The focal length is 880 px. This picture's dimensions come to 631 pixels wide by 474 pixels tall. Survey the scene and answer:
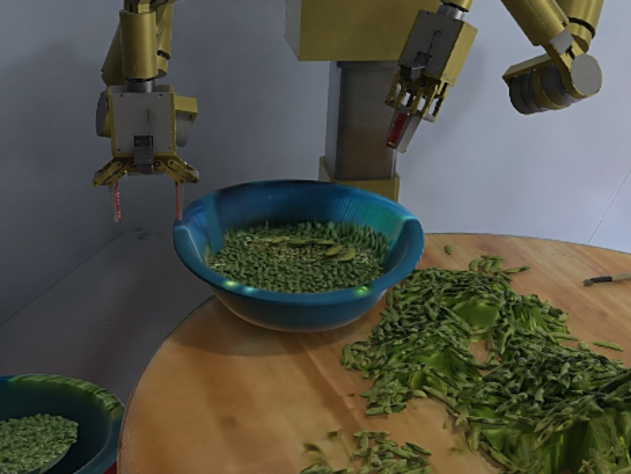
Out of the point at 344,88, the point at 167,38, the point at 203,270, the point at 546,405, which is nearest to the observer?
the point at 546,405

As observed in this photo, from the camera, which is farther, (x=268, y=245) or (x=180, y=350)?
(x=268, y=245)

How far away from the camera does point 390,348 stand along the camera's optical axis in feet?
4.304

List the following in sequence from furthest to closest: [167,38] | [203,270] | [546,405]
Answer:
[167,38] > [203,270] > [546,405]

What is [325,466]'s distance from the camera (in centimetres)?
109.7

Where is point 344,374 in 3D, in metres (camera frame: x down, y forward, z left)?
(0.199, 1.276, -0.042)

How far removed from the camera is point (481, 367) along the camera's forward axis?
1.300 metres

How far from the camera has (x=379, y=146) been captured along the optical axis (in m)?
1.721

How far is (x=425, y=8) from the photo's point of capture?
159.5 centimetres

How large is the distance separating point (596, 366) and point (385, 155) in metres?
0.675

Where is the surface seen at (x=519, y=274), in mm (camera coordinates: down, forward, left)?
(66, 1577, -360)

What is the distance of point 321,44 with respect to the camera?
5.208 ft

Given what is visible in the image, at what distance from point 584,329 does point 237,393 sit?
576 mm

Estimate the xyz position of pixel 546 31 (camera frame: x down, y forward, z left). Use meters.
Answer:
(-0.326, 1.424, -0.366)

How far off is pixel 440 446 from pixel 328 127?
813 mm

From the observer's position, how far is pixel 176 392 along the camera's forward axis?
3.986 feet

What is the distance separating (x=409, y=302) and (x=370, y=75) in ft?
1.502

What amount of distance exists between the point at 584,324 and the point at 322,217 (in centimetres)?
47.2

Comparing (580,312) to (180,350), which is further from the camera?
(580,312)

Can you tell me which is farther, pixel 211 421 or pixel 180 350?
pixel 180 350

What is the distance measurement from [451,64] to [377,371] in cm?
47.7

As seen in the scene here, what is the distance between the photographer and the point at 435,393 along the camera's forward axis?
1.233 m

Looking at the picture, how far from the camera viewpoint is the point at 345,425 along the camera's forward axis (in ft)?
3.842
